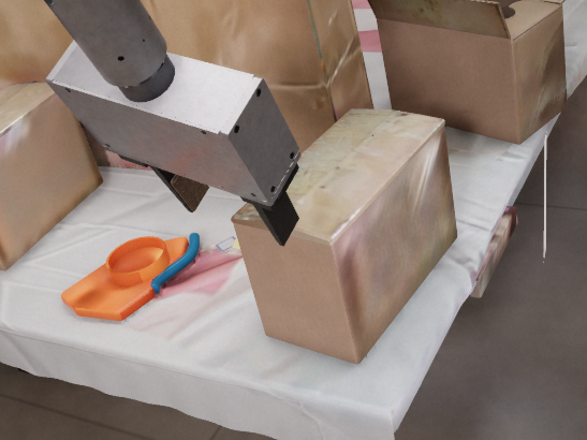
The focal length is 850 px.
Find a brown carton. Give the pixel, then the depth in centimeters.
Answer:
[345,194], 76.0 centimeters

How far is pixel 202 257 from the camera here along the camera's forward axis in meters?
1.00

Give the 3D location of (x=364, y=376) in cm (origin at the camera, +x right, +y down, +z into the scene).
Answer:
(6.5, 14.3, 77.9)

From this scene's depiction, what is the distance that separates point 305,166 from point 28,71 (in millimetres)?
566

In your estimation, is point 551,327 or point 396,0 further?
point 551,327

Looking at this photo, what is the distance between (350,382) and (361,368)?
0.02 meters

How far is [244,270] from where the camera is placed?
3.136 feet

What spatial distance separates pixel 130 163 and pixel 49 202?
0.14m

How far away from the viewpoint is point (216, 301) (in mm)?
921

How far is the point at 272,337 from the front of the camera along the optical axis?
848mm

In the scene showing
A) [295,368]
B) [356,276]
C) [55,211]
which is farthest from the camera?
[55,211]

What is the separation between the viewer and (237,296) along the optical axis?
2.997ft

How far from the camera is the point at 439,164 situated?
850 millimetres

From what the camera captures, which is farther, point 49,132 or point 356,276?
point 49,132

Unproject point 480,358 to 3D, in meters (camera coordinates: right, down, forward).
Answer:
(0.319, 0.237, 1.453)

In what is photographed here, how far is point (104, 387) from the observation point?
3.075ft

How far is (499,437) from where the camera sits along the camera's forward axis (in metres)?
1.31

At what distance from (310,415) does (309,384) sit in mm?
28
